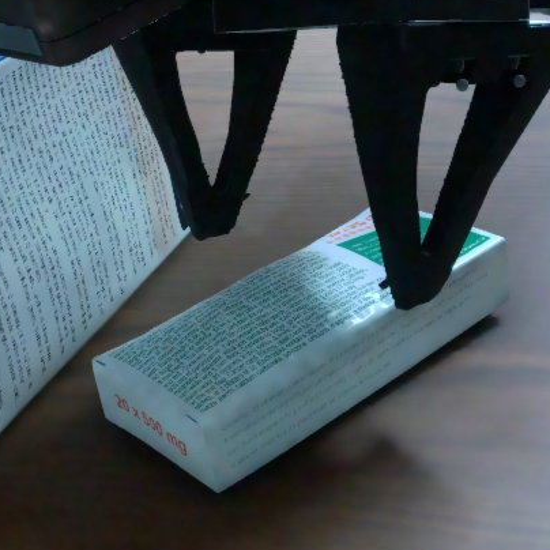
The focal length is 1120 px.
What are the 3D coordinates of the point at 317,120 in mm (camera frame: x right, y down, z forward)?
(21, -76, 554)

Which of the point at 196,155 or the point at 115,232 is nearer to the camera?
the point at 196,155

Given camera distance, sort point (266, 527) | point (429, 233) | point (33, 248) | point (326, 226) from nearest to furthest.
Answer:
1. point (266, 527)
2. point (429, 233)
3. point (33, 248)
4. point (326, 226)

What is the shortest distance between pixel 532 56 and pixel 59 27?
4.56 inches

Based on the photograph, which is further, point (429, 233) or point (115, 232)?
point (115, 232)

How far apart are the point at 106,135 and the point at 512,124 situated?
0.155m

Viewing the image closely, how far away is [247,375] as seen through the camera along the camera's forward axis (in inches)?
11.58

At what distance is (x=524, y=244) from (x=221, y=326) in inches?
5.44

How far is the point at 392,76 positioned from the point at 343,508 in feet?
0.351

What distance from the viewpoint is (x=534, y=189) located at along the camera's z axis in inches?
17.33

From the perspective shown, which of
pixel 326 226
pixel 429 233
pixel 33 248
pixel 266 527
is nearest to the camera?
pixel 266 527

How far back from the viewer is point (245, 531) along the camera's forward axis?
27.7 centimetres

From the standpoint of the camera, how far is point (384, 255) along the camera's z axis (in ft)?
0.952

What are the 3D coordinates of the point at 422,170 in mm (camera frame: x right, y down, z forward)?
(62, -44, 475)

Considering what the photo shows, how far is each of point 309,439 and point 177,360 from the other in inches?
1.68

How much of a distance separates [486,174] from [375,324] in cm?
5.2

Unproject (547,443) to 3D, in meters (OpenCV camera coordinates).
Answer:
(0.071, 0.044, 0.292)

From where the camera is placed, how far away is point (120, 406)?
314 millimetres

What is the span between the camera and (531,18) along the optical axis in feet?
2.186

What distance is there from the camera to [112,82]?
15.41 inches

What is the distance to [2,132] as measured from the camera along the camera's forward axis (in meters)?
0.332

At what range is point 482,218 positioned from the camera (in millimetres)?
423

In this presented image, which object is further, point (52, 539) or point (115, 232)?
point (115, 232)
